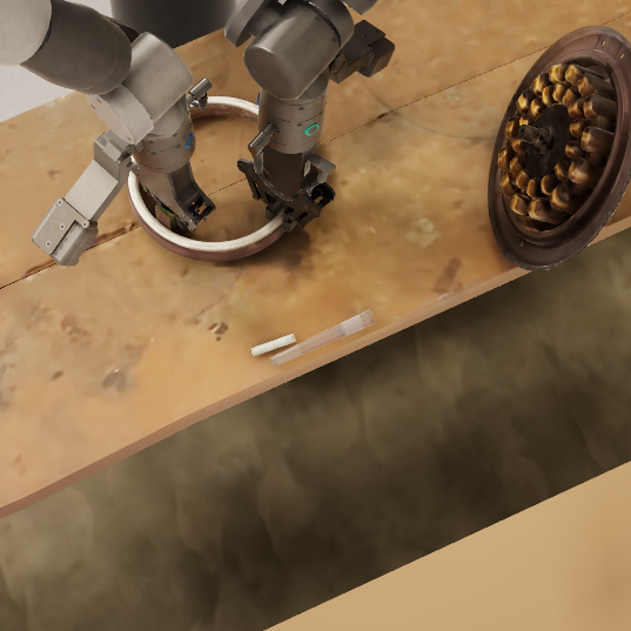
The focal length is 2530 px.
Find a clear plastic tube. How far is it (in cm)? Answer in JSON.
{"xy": [291, 353], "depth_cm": 226.6}
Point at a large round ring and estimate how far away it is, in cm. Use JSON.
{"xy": [142, 214], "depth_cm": 230.0}
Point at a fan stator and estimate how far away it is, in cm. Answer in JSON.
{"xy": [578, 168], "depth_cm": 219.0}
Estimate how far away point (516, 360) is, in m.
2.836
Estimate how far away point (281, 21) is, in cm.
206.1
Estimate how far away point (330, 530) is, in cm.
275.2
